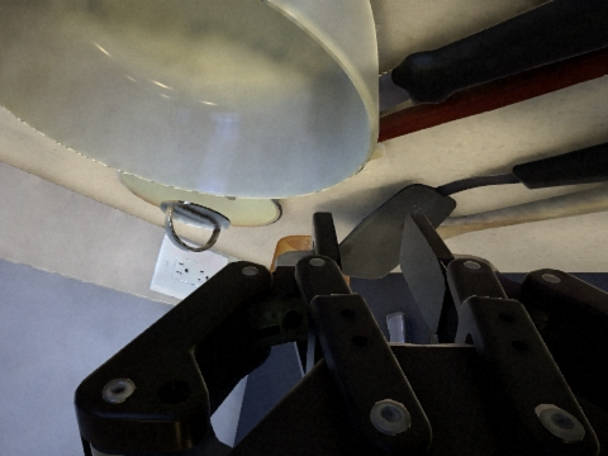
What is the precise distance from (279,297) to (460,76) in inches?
6.17

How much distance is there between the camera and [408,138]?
1.010 ft

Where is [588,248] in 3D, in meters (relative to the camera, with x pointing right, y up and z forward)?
(0.267, -0.020, 0.442)

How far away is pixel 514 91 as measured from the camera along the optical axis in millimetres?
233

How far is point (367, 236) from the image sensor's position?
1.303ft

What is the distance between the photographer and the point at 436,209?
1.283 feet

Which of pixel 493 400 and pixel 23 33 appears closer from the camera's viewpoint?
pixel 493 400

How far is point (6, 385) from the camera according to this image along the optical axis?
492 millimetres

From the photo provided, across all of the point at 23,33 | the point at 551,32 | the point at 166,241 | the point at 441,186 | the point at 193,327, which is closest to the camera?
the point at 193,327

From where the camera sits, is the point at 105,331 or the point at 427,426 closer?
the point at 427,426

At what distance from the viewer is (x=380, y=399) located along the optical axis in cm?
7.5

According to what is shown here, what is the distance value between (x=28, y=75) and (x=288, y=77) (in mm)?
134

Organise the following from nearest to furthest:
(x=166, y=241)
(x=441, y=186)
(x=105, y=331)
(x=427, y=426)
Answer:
(x=427, y=426)
(x=441, y=186)
(x=105, y=331)
(x=166, y=241)

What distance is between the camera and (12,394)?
49.5 centimetres

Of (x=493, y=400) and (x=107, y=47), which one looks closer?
(x=493, y=400)

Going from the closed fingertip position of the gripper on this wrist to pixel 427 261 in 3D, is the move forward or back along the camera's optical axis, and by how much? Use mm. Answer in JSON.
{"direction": "back", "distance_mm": 29}

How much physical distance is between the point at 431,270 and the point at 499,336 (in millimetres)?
48

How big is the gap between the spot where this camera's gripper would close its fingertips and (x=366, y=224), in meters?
0.217

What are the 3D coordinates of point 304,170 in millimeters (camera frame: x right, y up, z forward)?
(0, 32, 254)

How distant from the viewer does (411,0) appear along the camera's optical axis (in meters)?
0.200

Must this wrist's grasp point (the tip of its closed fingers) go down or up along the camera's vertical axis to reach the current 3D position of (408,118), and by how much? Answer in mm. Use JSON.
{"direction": "up", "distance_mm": 68}

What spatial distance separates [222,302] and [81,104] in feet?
0.643

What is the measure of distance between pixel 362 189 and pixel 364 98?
0.797ft

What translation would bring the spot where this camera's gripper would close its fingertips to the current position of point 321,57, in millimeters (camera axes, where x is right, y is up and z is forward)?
(-14, 92, 63)

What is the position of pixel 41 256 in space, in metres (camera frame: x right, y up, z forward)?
(-0.305, -0.033, 0.508)

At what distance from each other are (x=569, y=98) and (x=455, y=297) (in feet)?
0.603

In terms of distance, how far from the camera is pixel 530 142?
289mm
